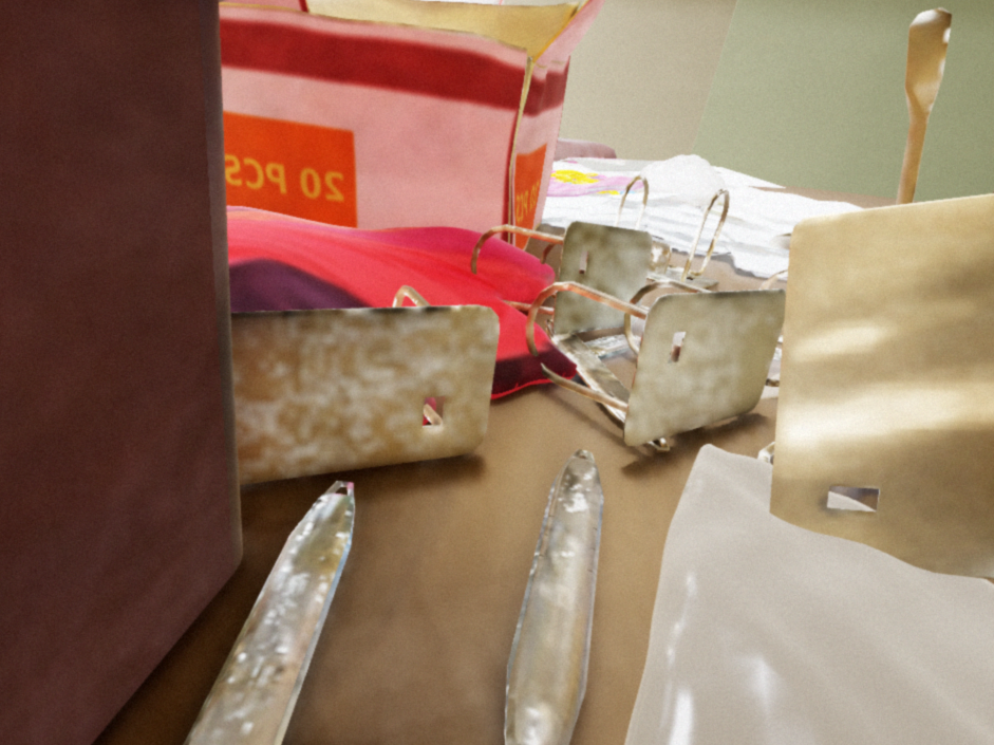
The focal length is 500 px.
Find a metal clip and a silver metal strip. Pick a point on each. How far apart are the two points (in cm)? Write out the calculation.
Metal clip: at (961, 425), depth ≈ 12.2 cm
Silver metal strip: at (538, 674), depth ≈ 10.9 cm
Offset across the image ≈ 11.8 cm
Depth offset = 12.2 − 10.9 = 1.3 cm
Distance = √(offset across the image² + depth offset²) = √(11.8² + 1.3²) = 11.9 cm
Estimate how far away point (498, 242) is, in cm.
36.0
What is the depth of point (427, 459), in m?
0.177
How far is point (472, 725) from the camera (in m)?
0.102
